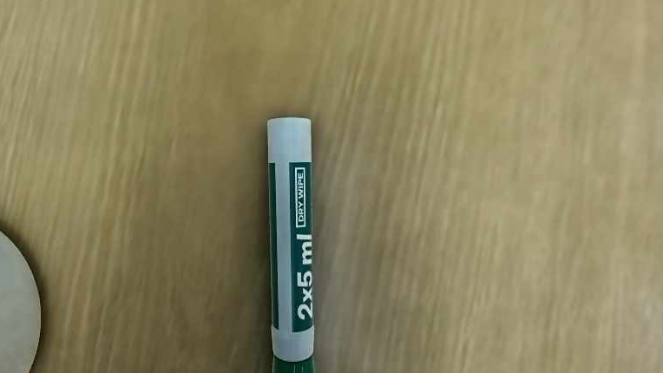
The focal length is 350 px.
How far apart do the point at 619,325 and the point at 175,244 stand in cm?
19.0

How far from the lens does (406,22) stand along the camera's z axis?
15.6 centimetres

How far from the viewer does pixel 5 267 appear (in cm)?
12.5

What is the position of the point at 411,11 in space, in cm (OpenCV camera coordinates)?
(3.4, -8.0, 15.6)

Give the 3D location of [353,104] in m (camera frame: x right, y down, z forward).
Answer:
(0.008, -0.038, 0.155)

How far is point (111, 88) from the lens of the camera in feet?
0.460

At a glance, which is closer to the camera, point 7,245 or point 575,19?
point 7,245

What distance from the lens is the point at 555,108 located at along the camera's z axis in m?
0.167

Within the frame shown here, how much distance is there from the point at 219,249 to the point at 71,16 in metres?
0.128

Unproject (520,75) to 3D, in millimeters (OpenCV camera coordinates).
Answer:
(81, -51, 164)

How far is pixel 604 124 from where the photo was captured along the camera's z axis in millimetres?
170

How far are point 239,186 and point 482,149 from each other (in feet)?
0.354

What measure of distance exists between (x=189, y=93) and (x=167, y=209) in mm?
53

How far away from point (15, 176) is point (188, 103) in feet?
0.280

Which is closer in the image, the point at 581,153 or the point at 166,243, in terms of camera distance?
the point at 166,243

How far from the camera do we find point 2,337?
11.8 cm

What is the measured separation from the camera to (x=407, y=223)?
6.35 inches

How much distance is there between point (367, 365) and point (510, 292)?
6.8 cm

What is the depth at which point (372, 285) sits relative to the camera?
6.34 inches

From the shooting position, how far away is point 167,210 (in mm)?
147
